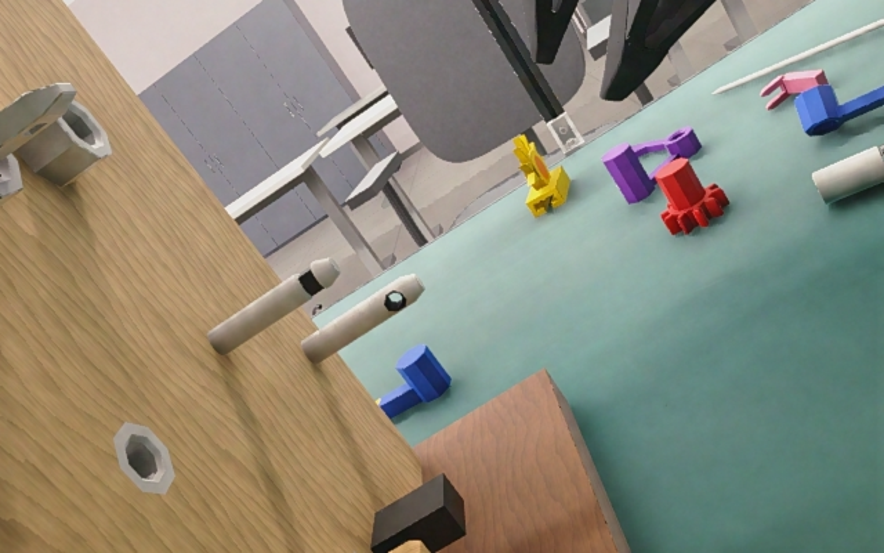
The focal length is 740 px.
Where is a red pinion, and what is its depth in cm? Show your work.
Position in the image: (692, 210)
Opposite edges: (671, 162), (703, 226)
Span in pixels = √((703 - 671)² + (226 - 162)²) = 72 px
Actual span ≈ 3.8 cm
Depth = focal length × actual span / span in pixels = 740 × 3.8 / 72 = 39.1 cm
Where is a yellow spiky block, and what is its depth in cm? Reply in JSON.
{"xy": [553, 187], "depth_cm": 54.2}
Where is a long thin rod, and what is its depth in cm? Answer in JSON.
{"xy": [876, 24], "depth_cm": 45.5}
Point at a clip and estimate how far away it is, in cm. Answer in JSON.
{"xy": [797, 82], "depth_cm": 44.4}
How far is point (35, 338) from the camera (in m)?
0.140
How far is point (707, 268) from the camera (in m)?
0.340
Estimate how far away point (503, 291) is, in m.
0.469
